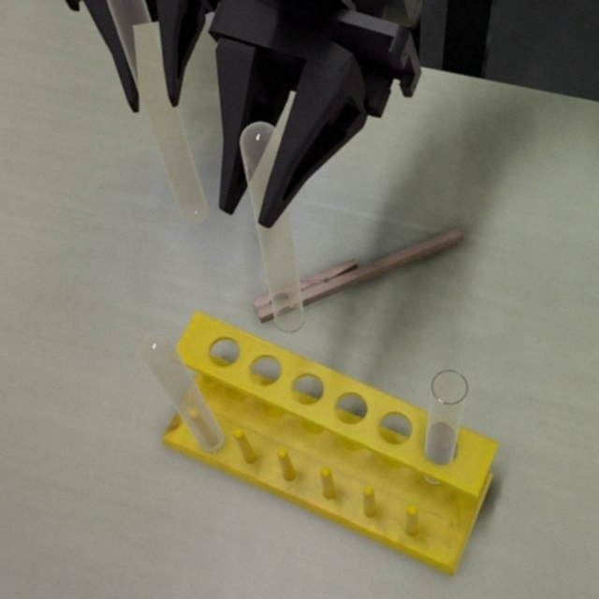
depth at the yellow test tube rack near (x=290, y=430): 68.9cm
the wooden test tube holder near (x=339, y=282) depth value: 73.8cm
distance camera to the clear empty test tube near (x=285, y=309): 56.4cm
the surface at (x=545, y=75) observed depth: 138.2cm
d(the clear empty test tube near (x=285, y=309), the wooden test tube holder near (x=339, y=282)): 18.0cm
